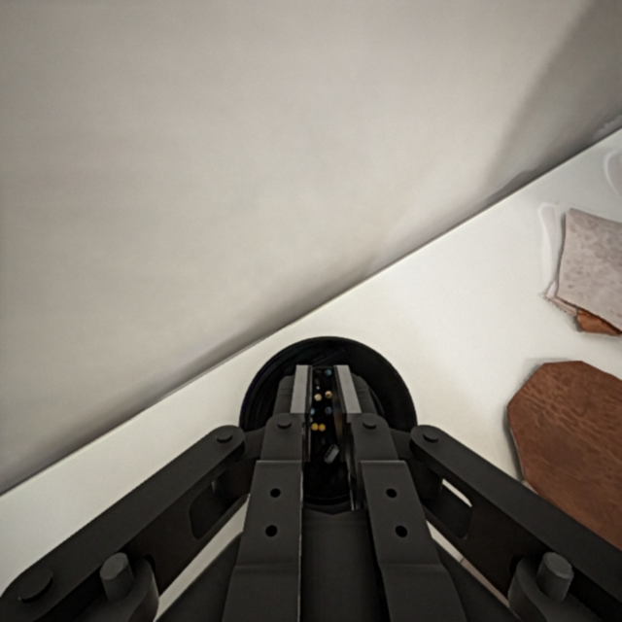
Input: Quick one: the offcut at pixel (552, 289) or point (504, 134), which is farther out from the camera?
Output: the offcut at pixel (552, 289)
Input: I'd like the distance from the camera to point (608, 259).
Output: roughly 10.5in
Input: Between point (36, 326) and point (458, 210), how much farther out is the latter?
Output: roughly 6.1in
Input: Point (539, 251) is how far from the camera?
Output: roughly 10.9in
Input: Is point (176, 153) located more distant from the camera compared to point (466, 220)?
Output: no
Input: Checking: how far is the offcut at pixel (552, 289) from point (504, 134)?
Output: roughly 5.1in
